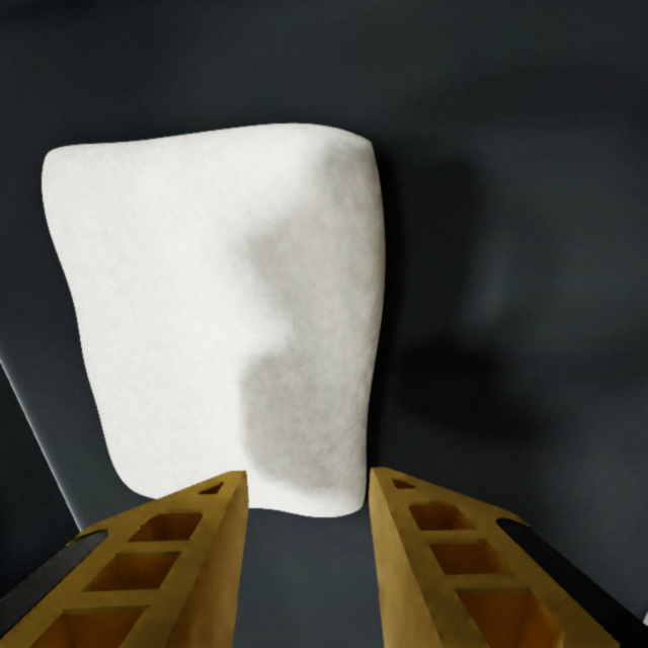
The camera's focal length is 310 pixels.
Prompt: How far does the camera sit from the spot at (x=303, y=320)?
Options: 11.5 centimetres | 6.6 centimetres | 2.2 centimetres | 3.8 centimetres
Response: 11.5 centimetres

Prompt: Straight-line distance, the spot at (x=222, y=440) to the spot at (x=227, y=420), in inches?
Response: 0.4 inches

